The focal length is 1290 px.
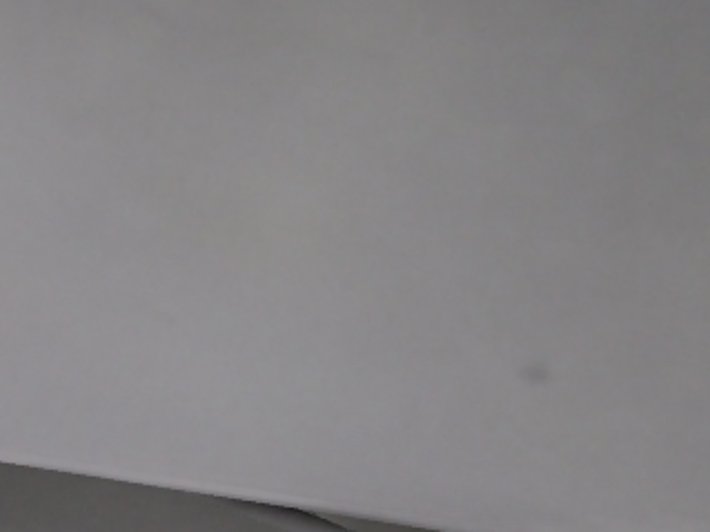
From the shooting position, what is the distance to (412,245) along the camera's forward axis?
0.280 m

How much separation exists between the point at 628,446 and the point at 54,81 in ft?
0.555

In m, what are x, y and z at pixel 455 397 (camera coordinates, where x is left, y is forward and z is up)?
(-0.024, 0.315, -0.031)

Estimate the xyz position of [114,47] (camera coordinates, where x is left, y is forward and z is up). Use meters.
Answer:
(0.046, 0.243, 0.042)

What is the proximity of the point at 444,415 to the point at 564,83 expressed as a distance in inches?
3.99

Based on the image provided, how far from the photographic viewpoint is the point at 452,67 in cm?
24.7

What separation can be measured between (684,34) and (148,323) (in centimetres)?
13.4

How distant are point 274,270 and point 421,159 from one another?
4.4 cm

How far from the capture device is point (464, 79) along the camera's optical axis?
0.249 m

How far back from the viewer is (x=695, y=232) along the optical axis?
0.911ft

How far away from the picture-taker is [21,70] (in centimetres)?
24.7

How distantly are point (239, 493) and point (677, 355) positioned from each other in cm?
11.8

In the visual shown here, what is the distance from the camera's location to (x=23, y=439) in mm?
328

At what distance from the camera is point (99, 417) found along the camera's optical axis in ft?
1.053

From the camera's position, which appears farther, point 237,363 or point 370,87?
point 237,363

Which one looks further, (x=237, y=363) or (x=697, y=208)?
(x=237, y=363)

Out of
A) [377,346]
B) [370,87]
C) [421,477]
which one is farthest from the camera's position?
[421,477]

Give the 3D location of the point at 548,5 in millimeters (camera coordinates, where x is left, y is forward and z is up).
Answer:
(-35, 238, 48)

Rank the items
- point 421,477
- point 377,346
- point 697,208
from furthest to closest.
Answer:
point 421,477
point 377,346
point 697,208

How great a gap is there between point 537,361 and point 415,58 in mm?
91

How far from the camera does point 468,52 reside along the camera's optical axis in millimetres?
245

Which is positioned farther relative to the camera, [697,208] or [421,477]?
[421,477]

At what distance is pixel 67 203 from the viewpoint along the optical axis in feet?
0.889
